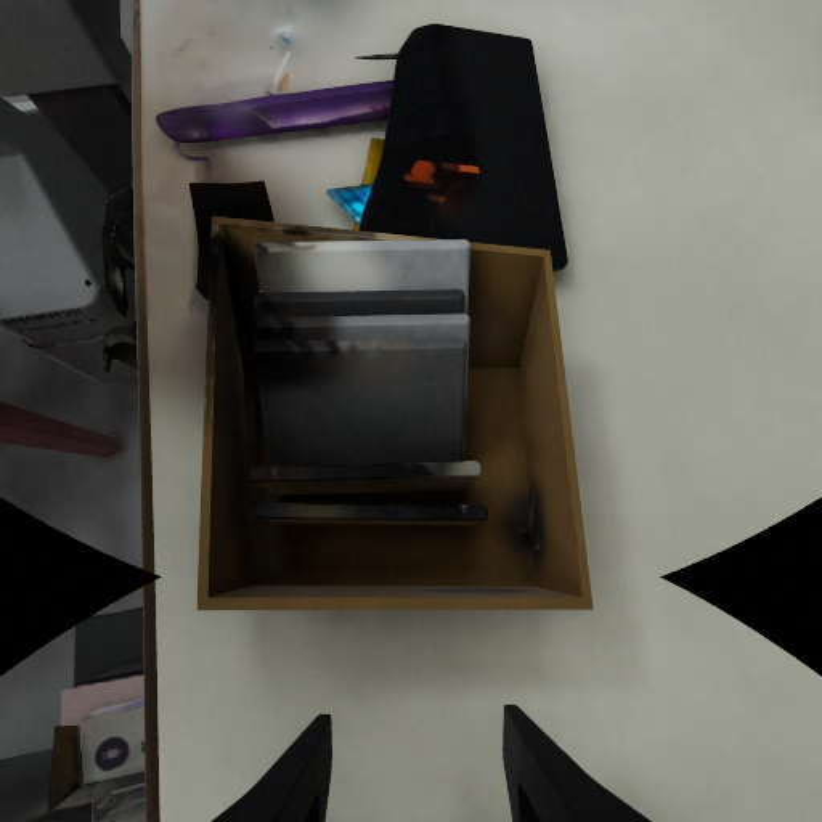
**Checking alignment with the purple stick at pixel (368,103): does the arm go left or right? Return JSON.**
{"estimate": "left"}

**Which way is the surface at (235,549) from the gripper, left or right? Return JSON.**
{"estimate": "left"}

**In this wrist-cam shot, is the surface at (537,363) on the left or the right side of the fingers? Return JSON.**
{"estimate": "right"}

**You're trying to reach the surface at (143,467). Move left or right? Return JSON.**
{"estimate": "left"}

**In the wrist cam, what up/down offset separates the end effector's pointing axis from the purple stick at pixel (368,103)? Answer in millimeters. Return JSON. Use signs: + is down.**
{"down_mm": -215}

**Robot, how far forward along the tool axis is the purple stick at pixel (368,103) from your fingertips? Answer in millimeters. Return JSON.**
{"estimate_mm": 150}

**Tell me whether the hand should shift up or down, as the wrist camera sees it, to point at the surface at (537,363). Return JSON.**
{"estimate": "up"}

**In the image, to point at the surface at (143,467), up or down for the end effector? Return JSON.**
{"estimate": "up"}

